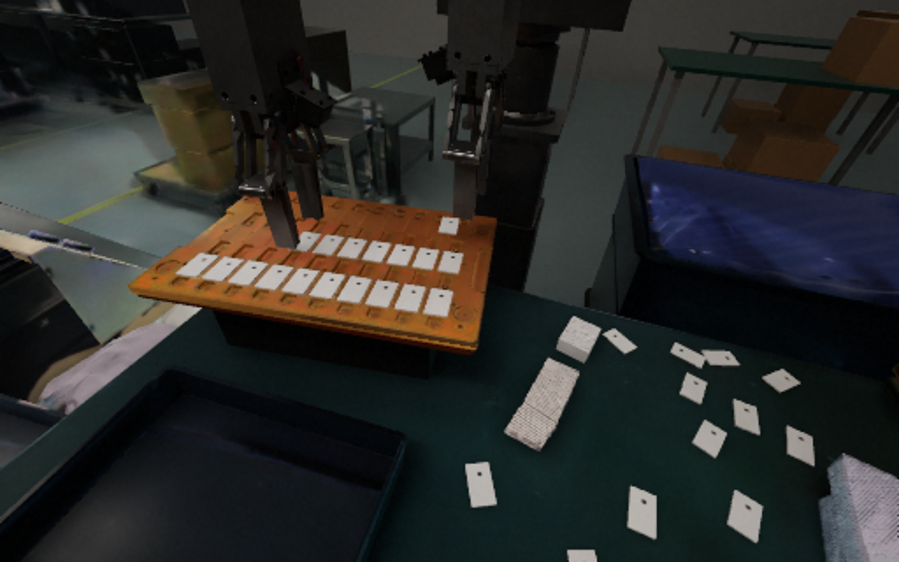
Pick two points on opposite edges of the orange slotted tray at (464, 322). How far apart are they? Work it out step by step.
Real size: about 31.6 cm
Opposite edges: (196, 237), (487, 284)
Apparent size = sqrt((487 - 196)^2 + (284 - 237)^2) = 295 px
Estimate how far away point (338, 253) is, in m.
0.40
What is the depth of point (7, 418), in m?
0.42
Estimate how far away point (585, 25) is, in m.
0.54
